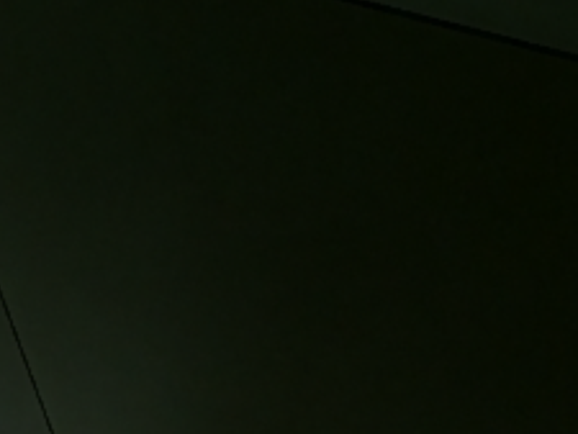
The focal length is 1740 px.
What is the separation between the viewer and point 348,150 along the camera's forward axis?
0.464 m

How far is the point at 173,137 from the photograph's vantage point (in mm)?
502

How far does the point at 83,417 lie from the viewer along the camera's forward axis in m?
0.664

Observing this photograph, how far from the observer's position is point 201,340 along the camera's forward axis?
0.574 meters

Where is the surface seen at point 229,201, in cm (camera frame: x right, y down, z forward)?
(-1.7, -0.5, 50.9)

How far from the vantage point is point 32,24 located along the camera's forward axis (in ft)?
1.638

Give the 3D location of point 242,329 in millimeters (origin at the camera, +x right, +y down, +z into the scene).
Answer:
(-15, 36, 556)

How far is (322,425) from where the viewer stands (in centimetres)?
57.1

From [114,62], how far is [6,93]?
2.20 inches

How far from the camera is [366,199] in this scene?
1.556ft

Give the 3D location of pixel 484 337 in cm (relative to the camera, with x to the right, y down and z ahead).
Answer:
(5.4, 3.4, 49.0)

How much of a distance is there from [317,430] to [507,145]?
175 millimetres

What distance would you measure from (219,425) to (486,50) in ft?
0.780

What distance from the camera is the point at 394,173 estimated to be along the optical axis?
46.0 cm

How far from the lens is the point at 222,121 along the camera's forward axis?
48.4 centimetres
